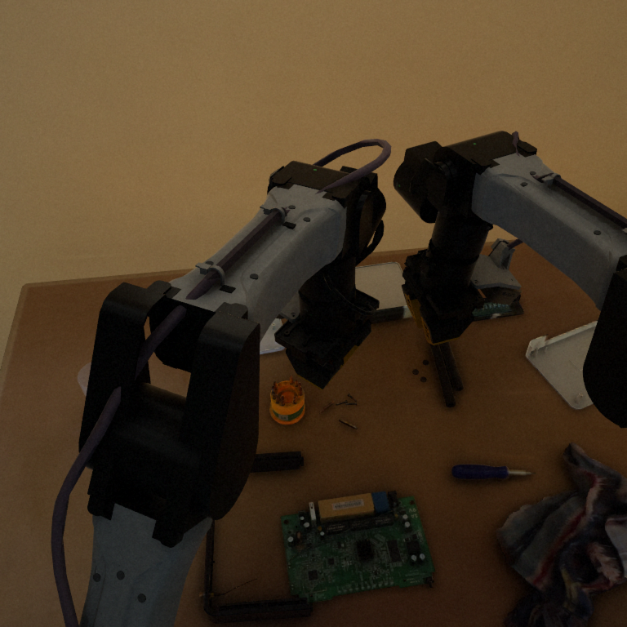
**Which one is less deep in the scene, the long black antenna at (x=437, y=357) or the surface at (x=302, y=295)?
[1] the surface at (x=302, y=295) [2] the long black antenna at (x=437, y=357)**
[1]

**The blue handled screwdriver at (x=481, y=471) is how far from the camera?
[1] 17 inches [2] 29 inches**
[2]

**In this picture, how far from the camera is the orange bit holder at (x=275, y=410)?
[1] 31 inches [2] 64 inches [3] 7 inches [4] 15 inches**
[1]

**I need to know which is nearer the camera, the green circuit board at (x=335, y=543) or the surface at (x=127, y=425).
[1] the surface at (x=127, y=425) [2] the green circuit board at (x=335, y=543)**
[1]

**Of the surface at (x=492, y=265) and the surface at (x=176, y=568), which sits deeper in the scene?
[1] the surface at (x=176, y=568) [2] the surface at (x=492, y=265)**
[2]

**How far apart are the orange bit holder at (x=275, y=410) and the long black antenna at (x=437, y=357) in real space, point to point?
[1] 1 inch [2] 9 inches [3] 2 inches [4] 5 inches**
[2]

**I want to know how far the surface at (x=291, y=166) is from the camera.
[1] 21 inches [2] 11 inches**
[1]

